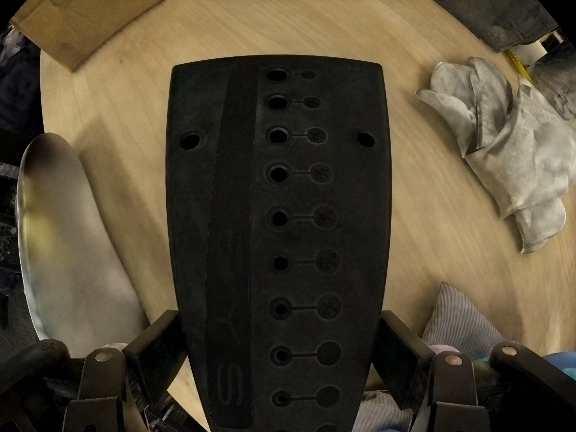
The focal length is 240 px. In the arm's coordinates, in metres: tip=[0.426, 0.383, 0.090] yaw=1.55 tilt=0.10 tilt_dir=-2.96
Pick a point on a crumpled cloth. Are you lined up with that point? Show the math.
Crumpled cloth: pixel (541, 165)
Where the gripper would land: (281, 295)
Gap right in the picture ~ 0.202 m
Gap up in the picture ~ 0.095 m
Picture right, in the arm's axes = (cos(yaw), sin(yaw)) = (cos(1.55), sin(1.55)) = (0.021, 1.000)
Picture up, in the arm's axes = (-sin(yaw), cos(yaw)) = (-1.000, 0.021)
Move = gap right * picture right + gap up * picture up = 0.202 * (0.021, 1.000) + 0.095 * (-1.000, 0.021) = (-0.091, 0.204) m
Target = tip + move = (0.426, 0.383) + (-0.091, 0.204) = (0.335, 0.587) m
Length of the move = sqrt((-0.091)**2 + 0.204**2) = 0.223 m
Lined up (within 0.02 m)? 0.223 >= 0.02, so no
